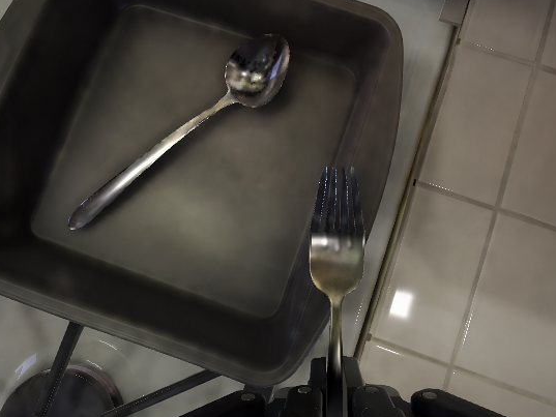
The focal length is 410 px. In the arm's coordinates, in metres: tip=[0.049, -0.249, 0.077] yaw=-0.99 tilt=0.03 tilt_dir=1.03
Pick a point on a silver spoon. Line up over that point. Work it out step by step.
Silver spoon: pixel (265, 57)
Going straight down, the gripper lands at: (331, 328)
Error right in the image: about -0.045 m
Error up in the image: about 0.181 m
Image right, in the arm's axes = (cos(yaw), sin(yaw)) = (cos(-0.99), sin(-0.99)) = (0.549, -0.836)
Image up, in the arm's axes = (-sin(yaw), cos(yaw)) = (0.836, 0.549)
Move = error right * image right + error up * image up = -0.045 * (0.549, -0.836) + 0.181 * (0.836, 0.549) = (0.127, 0.137) m
Goal = tip + move = (0.049, -0.249) + (0.127, 0.137) = (0.176, -0.112) m
Length of the move = sqrt(0.127^2 + 0.137^2) = 0.187 m
Lined up before the move (within 0.02 m)? 0.187 >= 0.02, so no
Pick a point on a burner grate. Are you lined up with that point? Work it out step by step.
Burner grate: pixel (152, 396)
Going straight down, the gripper lands at: (331, 328)
Error right in the image: about -0.111 m
Error up in the image: about -0.036 m
Image right, in the arm's axes = (cos(yaw), sin(yaw)) = (cos(-0.99), sin(-0.99)) = (0.549, -0.836)
Image up, in the arm's axes = (-sin(yaw), cos(yaw)) = (0.836, 0.549)
Move = error right * image right + error up * image up = -0.111 * (0.549, -0.836) + (-0.036) * (0.836, 0.549) = (-0.091, 0.073) m
Goal = tip + move = (0.049, -0.249) + (-0.091, 0.073) = (-0.042, -0.176) m
Length of the move = sqrt((-0.091)^2 + 0.073^2) = 0.117 m
Lined up (within 0.02 m)? 0.117 >= 0.02, so no
